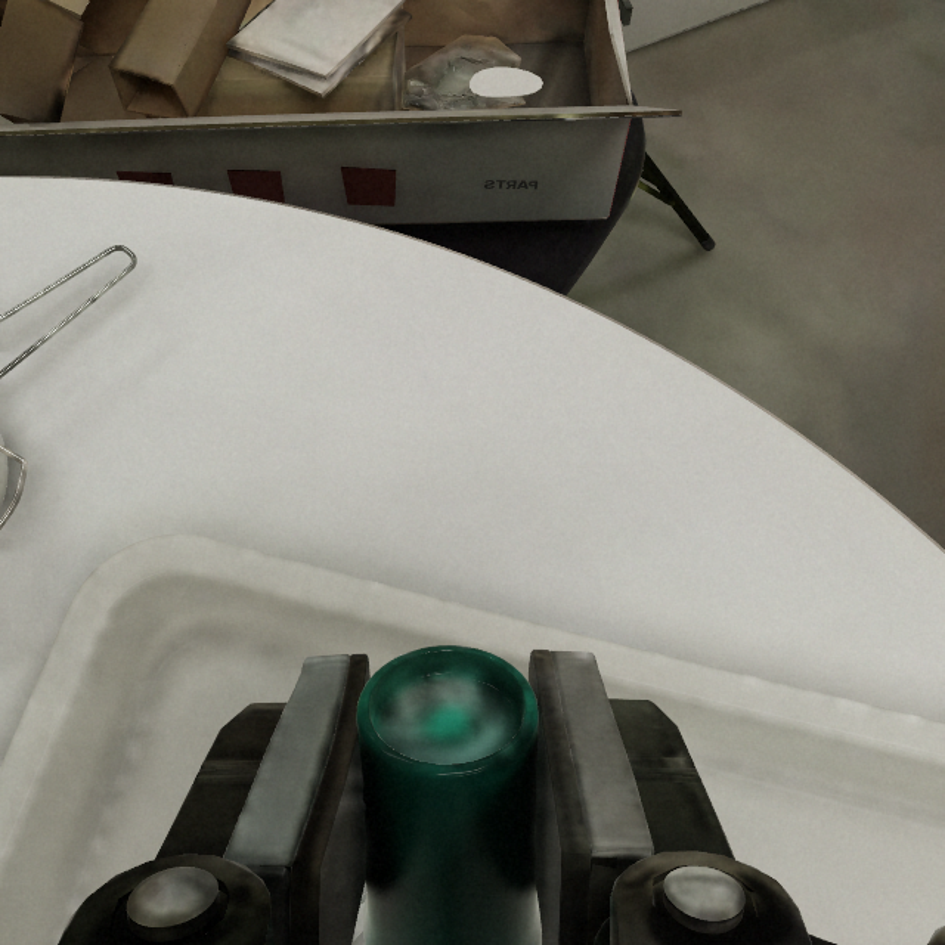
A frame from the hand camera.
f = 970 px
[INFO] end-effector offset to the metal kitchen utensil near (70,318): left by 5 inches, up by 1 inch, forward by 10 inches
